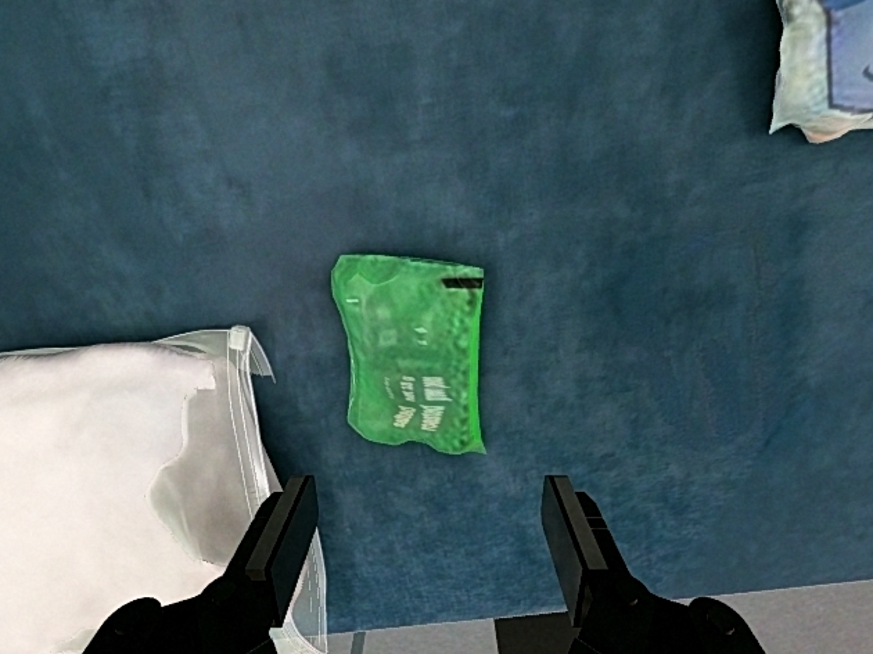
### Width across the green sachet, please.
~58 mm.

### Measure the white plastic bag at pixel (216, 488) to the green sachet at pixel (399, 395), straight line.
~89 mm.

